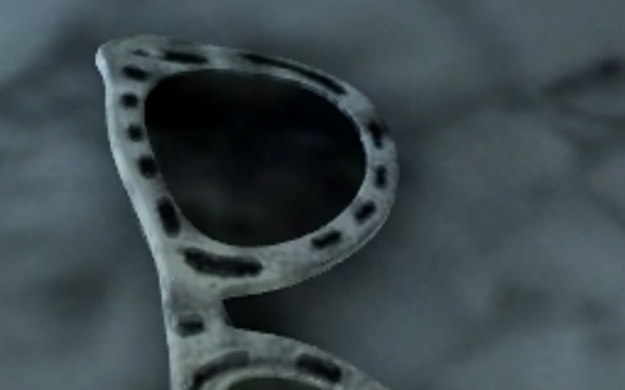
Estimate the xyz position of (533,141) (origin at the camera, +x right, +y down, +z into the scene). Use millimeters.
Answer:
(35, -9, 407)

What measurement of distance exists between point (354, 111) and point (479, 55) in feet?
0.095

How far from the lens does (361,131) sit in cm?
39.8

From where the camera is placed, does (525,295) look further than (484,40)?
No

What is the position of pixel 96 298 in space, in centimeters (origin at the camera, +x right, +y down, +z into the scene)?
(-3.3, 1.6, 39.2)

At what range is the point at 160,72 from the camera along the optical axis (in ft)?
1.309

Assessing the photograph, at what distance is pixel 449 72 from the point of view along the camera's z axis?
1.366 ft

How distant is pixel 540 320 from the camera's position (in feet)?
1.267

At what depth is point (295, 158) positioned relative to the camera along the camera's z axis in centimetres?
38.8

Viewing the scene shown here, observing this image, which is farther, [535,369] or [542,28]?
[542,28]

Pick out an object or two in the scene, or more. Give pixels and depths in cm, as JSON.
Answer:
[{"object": "sunglasses", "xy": [263, 175], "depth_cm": 38.3}]

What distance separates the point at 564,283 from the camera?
39.0 centimetres

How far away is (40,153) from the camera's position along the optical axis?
0.410m

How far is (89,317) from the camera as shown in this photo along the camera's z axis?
390 millimetres

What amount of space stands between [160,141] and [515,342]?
0.062 m

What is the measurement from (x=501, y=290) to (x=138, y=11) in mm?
83

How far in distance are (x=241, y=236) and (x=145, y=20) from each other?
0.065 meters
